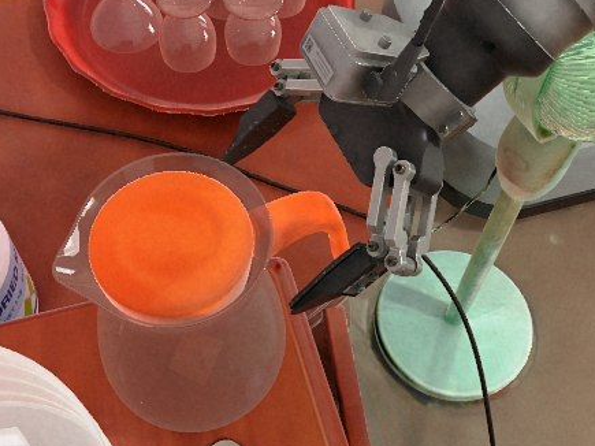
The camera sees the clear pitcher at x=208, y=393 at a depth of 466 mm.
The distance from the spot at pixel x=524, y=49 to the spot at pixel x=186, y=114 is 556 mm.
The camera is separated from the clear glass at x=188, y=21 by 841 mm.
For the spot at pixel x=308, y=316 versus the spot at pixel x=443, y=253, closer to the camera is the spot at pixel x=308, y=316.
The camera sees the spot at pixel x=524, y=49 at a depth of 357 mm.
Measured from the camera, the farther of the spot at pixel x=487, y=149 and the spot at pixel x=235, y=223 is the spot at pixel x=487, y=149.
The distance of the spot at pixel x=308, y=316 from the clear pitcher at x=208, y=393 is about 287 mm.
